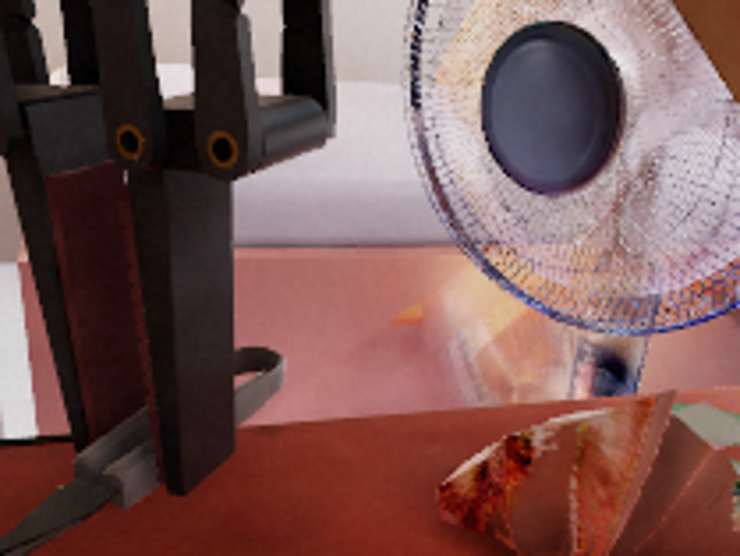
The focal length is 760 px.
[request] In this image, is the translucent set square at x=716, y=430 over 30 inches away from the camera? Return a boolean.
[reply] false
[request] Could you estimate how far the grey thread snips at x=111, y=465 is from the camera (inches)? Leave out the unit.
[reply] 6.4
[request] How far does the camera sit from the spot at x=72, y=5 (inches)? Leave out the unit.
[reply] 6.6
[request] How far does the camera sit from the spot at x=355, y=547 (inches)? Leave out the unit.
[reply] 8.6
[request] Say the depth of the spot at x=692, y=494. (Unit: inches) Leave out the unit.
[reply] 7.9
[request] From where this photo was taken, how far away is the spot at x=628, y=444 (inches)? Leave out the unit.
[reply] 6.8
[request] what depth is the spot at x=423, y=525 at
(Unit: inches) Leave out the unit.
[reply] 9.1
